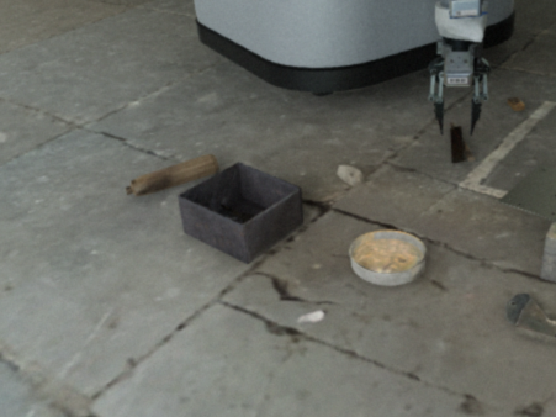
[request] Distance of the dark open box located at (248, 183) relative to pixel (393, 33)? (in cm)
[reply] 42.0 cm
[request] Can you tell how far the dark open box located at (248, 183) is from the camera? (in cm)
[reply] 94.1 cm
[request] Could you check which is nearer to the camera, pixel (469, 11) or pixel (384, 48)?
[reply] pixel (469, 11)
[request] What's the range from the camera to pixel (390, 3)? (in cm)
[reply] 110.0 cm
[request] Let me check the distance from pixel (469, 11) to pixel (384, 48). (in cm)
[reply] 30.4 cm
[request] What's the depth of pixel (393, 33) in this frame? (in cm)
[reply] 113.3 cm
